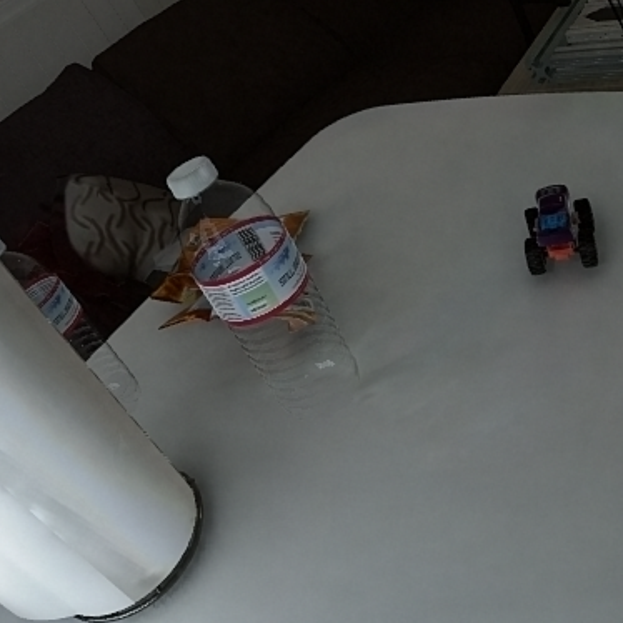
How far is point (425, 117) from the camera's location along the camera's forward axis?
0.777 metres

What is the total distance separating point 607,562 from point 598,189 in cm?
33.7

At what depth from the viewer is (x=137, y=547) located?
360 millimetres

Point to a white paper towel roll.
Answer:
(20, 512)

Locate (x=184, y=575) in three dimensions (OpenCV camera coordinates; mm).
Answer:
(-79, 169, 395)

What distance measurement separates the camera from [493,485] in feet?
1.172

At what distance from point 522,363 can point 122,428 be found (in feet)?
0.838

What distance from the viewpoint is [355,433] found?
1.424ft

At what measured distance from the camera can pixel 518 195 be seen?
567mm

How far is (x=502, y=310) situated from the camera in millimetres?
466

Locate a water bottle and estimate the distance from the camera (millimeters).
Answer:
(260,280), 381 millimeters

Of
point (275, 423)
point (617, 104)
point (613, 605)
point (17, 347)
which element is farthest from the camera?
point (617, 104)

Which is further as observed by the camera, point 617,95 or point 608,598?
point 617,95

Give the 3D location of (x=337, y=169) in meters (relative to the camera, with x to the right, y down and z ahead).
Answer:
(0.033, -0.166, 0.768)

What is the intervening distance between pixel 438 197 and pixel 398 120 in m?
0.222

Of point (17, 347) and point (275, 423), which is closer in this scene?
point (17, 347)

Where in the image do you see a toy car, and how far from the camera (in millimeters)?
(548, 225), 441 millimeters

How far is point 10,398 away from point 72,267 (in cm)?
119.8

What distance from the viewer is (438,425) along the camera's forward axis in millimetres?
409

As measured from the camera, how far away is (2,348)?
29.7 cm
